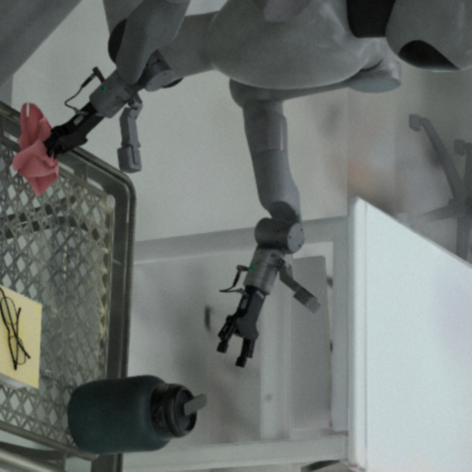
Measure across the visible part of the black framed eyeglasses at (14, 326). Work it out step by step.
Physical size ≈ 12.0 cm
Opposite edges: (7, 297), (23, 363)
Apparent size = sqrt((23 - 7)^2 + (363 - 297)^2) = 68 px
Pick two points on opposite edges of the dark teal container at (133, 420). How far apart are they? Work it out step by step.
Physical size ≈ 13.7 cm
Opposite edges: (117, 378), (124, 453)
Apparent size = sqrt((124 - 117)^2 + (453 - 378)^2) = 75 px
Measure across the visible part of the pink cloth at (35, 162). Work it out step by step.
Physical size ≈ 16.8 cm
Opposite edges: (35, 105), (35, 196)
Apparent size = 196 - 105 = 91 px
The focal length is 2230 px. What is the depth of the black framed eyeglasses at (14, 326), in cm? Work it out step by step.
Depth = focal length * physical size / apparent size = 2230 * 12.0 / 68 = 393.5 cm
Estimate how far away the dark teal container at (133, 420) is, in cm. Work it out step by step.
Depth = focal length * physical size / apparent size = 2230 * 13.7 / 75 = 407.3 cm
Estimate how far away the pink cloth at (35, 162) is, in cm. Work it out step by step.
Depth = focal length * physical size / apparent size = 2230 * 16.8 / 91 = 411.7 cm
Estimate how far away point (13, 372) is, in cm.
388.8
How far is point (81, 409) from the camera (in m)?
4.085
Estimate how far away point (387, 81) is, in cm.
430.4
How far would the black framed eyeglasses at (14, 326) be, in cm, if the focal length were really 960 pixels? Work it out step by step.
Depth = focal length * physical size / apparent size = 960 * 12.0 / 68 = 169.4 cm
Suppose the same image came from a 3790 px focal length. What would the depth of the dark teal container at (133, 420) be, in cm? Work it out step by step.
Depth = focal length * physical size / apparent size = 3790 * 13.7 / 75 = 692.3 cm
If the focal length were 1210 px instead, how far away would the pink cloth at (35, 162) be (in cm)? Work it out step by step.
Depth = focal length * physical size / apparent size = 1210 * 16.8 / 91 = 223.4 cm
